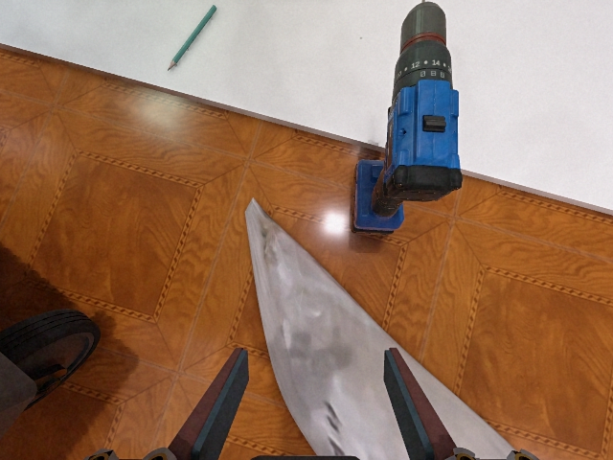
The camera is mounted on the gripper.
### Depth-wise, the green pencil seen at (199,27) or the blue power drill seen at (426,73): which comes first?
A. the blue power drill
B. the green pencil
A

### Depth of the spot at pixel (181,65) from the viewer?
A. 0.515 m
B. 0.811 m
A

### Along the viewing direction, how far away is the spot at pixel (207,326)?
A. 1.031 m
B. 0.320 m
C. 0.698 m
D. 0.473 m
D

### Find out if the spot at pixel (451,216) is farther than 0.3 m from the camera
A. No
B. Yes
B

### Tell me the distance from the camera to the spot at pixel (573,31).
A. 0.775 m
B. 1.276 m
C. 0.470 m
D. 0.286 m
C

